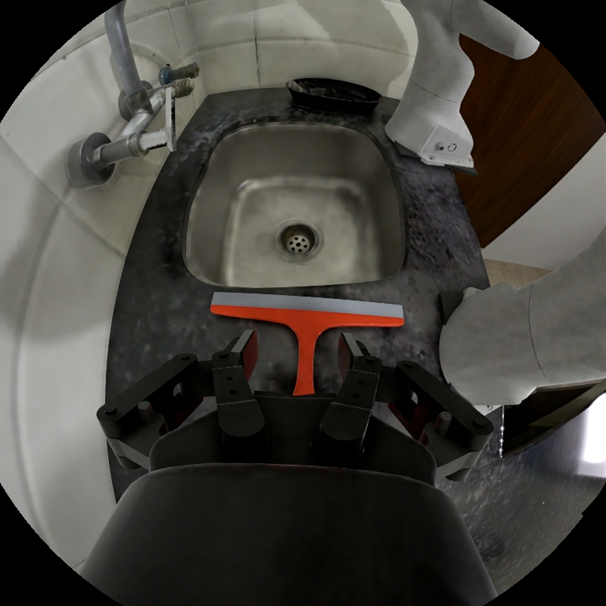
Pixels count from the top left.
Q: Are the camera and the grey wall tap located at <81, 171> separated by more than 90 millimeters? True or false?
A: true
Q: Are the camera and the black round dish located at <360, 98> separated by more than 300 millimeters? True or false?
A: true
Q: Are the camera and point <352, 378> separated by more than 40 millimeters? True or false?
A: true
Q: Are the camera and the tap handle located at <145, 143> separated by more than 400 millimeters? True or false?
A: false
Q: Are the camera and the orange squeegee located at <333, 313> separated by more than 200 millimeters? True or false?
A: true
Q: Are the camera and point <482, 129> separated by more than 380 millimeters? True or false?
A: true
